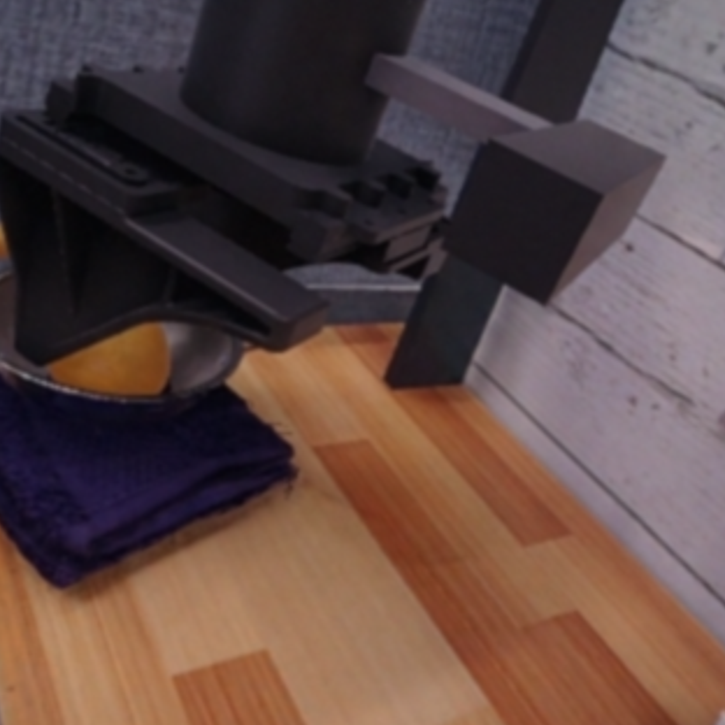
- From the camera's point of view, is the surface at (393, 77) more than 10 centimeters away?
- Yes
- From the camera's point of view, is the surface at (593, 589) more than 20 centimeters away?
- Yes
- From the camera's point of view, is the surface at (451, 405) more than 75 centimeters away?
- No
